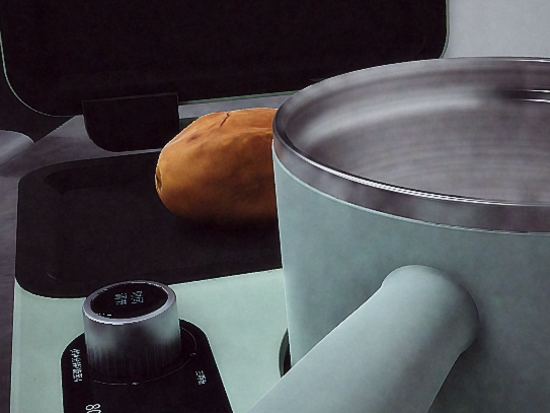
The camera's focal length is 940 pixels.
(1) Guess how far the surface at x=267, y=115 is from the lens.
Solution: 45.8 cm.
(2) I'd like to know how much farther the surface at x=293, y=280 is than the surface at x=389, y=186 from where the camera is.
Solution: 5.2 cm.
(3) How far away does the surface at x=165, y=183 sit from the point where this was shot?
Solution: 44.3 cm.
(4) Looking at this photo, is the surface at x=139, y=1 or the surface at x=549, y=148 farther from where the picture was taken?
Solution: The surface at x=139, y=1.
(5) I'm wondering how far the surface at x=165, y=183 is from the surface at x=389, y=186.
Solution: 21.6 cm.
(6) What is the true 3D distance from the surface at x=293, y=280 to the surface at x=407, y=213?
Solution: 6.4 cm.
